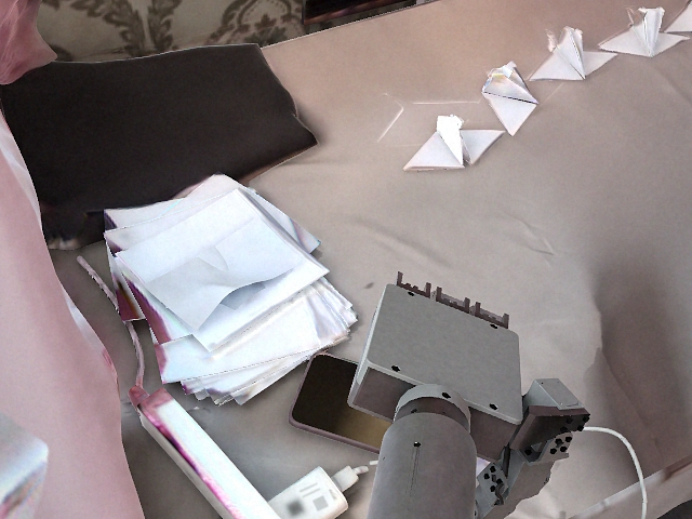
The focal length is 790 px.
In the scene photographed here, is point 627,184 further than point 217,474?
Yes

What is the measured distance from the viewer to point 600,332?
789mm

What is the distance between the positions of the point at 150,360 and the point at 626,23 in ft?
2.613

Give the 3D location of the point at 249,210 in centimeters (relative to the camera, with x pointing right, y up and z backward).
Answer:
(-10.1, 5.1, -82.6)

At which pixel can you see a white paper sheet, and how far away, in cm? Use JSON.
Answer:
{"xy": [253, 261], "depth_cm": 78.3}

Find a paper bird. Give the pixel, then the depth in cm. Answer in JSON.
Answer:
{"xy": [646, 31], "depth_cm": 106.0}

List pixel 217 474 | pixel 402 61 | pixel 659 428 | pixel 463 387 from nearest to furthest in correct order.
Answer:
pixel 463 387
pixel 217 474
pixel 659 428
pixel 402 61

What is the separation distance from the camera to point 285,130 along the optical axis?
910mm

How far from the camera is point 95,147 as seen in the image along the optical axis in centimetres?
87.5

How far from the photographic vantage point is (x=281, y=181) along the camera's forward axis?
0.891 metres

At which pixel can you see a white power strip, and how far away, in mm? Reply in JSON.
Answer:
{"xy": [194, 460], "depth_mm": 647}

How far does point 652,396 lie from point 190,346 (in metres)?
0.434

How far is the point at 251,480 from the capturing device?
26.73 inches

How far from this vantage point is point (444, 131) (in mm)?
927

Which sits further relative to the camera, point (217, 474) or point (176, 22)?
point (176, 22)

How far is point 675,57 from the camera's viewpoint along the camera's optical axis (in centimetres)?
106.1

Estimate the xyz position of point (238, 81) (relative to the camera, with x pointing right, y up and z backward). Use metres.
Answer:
(-0.130, 0.216, -0.963)

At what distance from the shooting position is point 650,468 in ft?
2.303

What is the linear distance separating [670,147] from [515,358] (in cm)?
56.9

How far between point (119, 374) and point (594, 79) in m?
0.693
